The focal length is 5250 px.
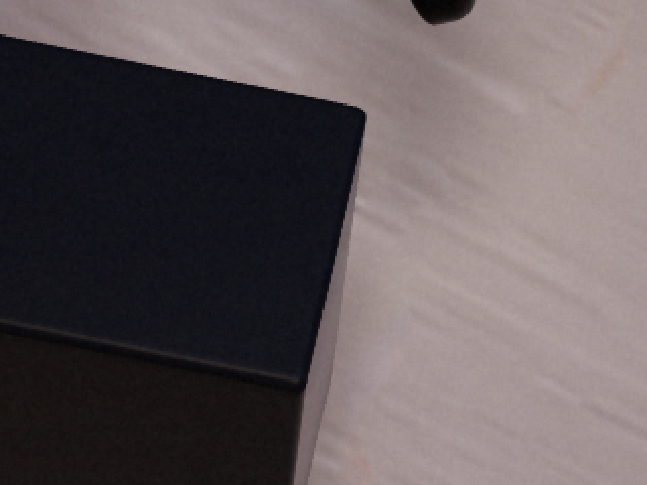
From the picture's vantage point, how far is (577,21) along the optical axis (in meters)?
0.689

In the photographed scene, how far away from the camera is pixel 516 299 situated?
669 millimetres

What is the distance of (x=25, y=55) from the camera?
60.0cm

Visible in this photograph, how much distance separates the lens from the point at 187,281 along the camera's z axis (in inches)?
23.15

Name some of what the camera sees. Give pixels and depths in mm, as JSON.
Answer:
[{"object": "black box", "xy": [25, 386], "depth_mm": 596}]

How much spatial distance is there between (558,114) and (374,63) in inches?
0.98

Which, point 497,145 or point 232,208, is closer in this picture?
point 232,208

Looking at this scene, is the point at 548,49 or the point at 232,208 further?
the point at 548,49

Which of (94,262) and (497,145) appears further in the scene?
(497,145)

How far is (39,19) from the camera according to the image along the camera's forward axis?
68.4 cm

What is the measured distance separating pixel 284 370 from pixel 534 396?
85mm

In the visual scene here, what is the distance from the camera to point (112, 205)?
59.2 cm

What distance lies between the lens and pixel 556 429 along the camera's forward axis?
661mm

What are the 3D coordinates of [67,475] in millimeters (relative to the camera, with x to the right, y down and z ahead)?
(-30, 27, 615)

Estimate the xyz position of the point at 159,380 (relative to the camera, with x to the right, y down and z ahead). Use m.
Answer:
(-0.018, 0.015, 0.588)

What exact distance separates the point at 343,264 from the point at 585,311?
0.183 feet

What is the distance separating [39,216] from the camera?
0.591 m

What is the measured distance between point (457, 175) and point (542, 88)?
0.017 metres
